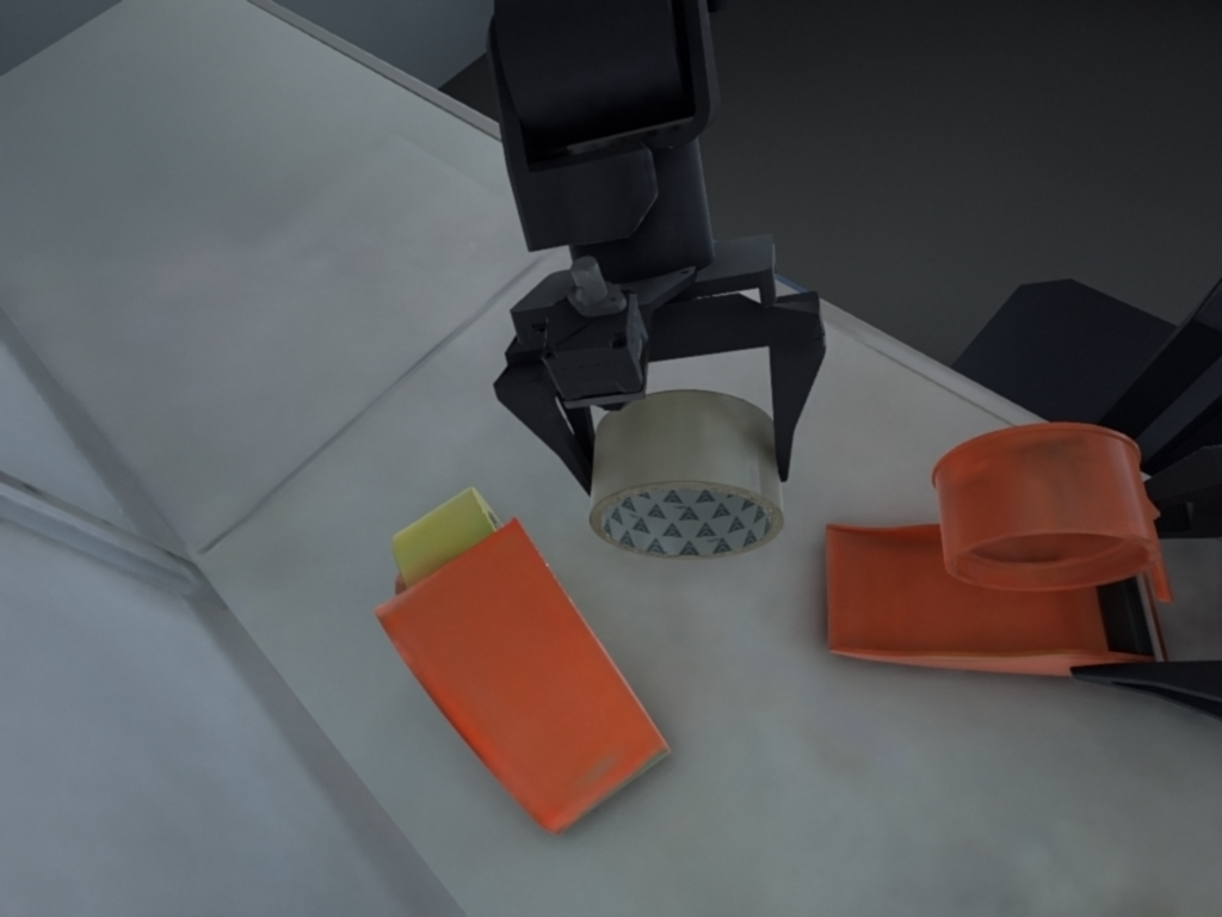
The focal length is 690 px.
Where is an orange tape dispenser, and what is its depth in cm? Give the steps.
Position in the image: (1003, 586)
Edges: (826, 556), (1159, 545)
Span in the image = √((1159 - 826)² + (556 - 545)²) = 333 px
True span ≈ 15.0 cm
Depth = focal length × true span / span in the image = 690 × 15.0 / 333 = 31.1 cm
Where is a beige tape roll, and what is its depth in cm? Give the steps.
Position in the image: (697, 480)
Edges: (593, 474), (777, 474)
Span in the image = 777 - 593 = 184 px
True span ≈ 8.0 cm
Depth = focal length × true span / span in the image = 690 × 8.0 / 184 = 30.0 cm
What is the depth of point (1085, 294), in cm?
124.9
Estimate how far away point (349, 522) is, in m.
0.45
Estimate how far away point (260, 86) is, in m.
0.71
